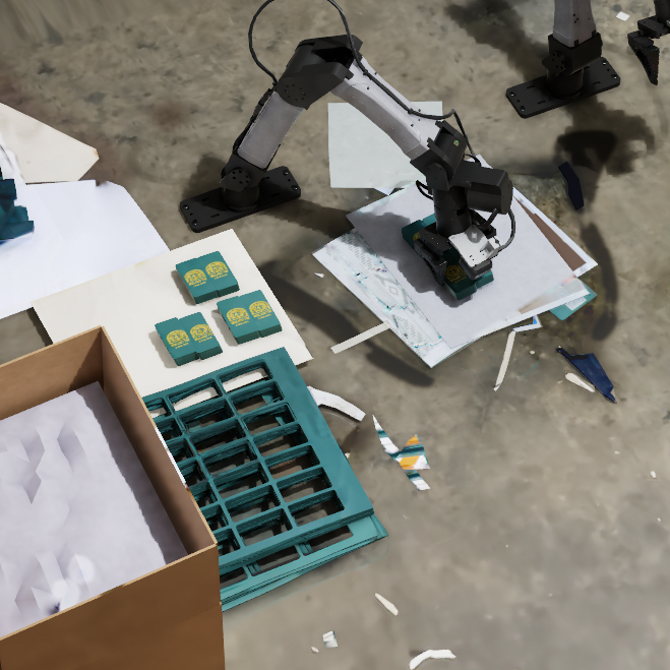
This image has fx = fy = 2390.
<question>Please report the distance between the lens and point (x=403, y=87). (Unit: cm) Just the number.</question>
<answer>421</answer>
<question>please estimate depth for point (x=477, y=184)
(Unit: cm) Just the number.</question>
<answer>376</answer>
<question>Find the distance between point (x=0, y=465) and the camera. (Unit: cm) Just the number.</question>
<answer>332</answer>
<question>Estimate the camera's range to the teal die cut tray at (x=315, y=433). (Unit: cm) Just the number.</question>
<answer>370</answer>
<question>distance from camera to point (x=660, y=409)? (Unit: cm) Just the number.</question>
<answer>379</answer>
